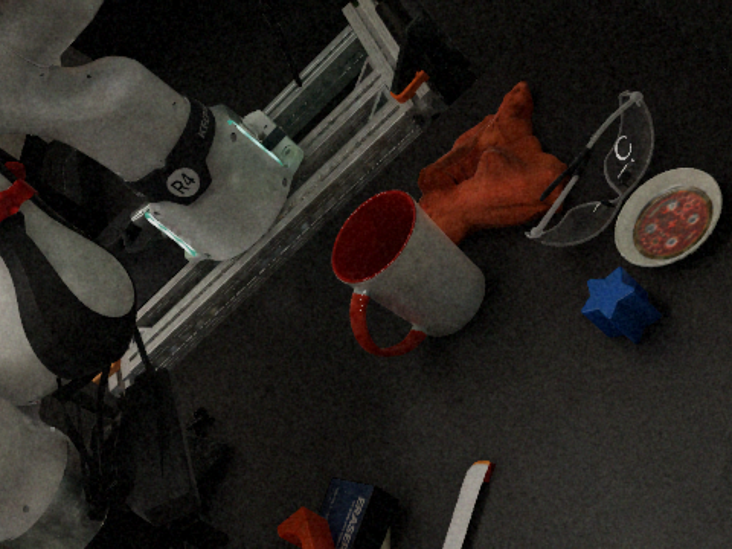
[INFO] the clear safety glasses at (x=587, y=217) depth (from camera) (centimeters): 92
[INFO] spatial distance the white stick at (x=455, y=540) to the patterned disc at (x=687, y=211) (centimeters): 30
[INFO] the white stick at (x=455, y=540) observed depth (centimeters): 83
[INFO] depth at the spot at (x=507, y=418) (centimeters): 87
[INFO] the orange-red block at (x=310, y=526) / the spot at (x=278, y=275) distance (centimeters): 39
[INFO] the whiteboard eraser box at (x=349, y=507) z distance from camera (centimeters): 87
